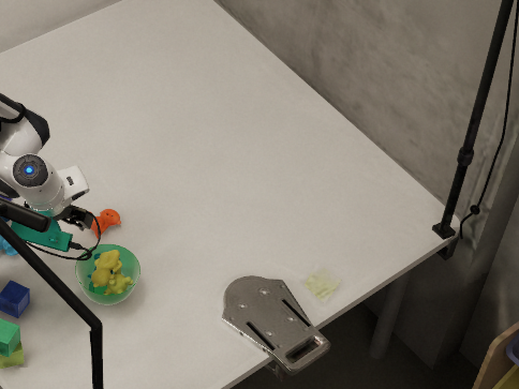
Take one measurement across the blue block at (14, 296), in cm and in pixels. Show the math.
Real size ≈ 7.5 cm
Edge pixels: (6, 313), (21, 285)
Apparent size = √((21 − 6)² + (313 − 285)²) = 32 px
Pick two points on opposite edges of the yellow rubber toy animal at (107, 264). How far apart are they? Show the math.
Real size ≈ 9.4 cm
Edge pixels: (93, 282), (118, 252)
Apparent size = √((118 − 93)² + (282 − 252)²) = 39 px
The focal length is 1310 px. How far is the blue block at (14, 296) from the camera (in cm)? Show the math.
Distance from the camera = focal length × real size ÷ apparent size = 1310 × 7.5 ÷ 32 = 307.0 cm
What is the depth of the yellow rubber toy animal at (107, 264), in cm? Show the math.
Distance from the camera = focal length × real size ÷ apparent size = 1310 × 9.4 ÷ 39 = 315.7 cm
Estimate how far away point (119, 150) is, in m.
3.43
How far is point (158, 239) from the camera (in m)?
3.24
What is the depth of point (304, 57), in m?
3.64
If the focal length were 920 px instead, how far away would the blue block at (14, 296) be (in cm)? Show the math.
Distance from the camera = focal length × real size ÷ apparent size = 920 × 7.5 ÷ 32 = 215.6 cm
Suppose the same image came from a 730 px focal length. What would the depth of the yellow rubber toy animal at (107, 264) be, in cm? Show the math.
Distance from the camera = focal length × real size ÷ apparent size = 730 × 9.4 ÷ 39 = 175.9 cm
